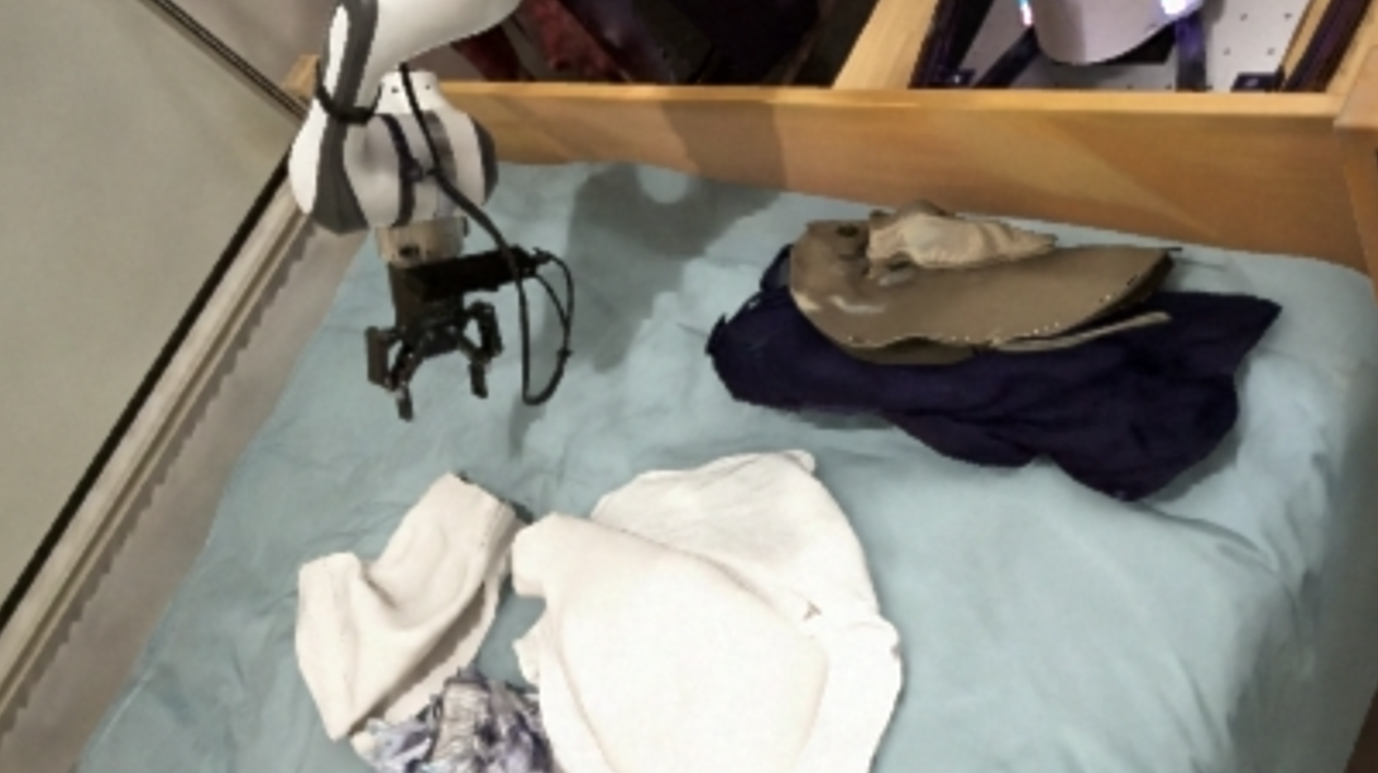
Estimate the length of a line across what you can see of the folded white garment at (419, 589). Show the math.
Physical size ≈ 32.2 cm
Opposite edges: (307, 683), (513, 511)
Size in the image = √((513 − 307)² + (683 − 511)²) = 268 px
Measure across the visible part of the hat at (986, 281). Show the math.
Physical size ≈ 33.2 cm
Opposite edges: (791, 281), (1161, 281)
Size in the image = 1161 − 791 = 370 px
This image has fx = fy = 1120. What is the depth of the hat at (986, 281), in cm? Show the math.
Distance from the camera = focal length × physical size / size in the image = 1120 × 33.2 / 370 = 100.5 cm
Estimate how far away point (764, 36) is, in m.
2.27
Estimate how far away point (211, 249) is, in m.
2.10
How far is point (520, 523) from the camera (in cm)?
126.0
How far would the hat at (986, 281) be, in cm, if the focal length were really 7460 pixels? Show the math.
Distance from the camera = focal length × physical size / size in the image = 7460 × 33.2 / 370 = 669.4 cm
